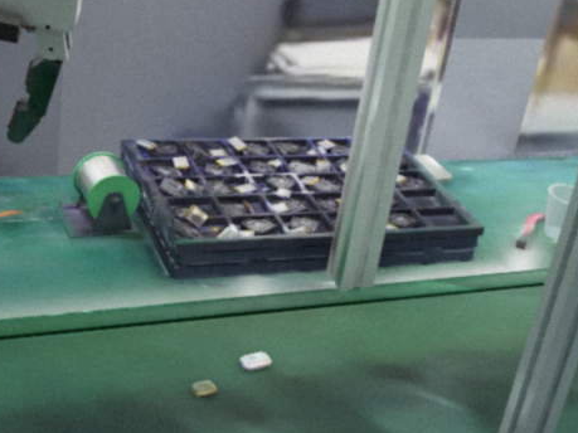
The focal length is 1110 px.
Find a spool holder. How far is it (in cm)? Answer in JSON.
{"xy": [107, 205], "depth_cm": 143.4}
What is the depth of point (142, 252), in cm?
142.9
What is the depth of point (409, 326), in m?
1.388
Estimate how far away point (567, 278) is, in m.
0.976
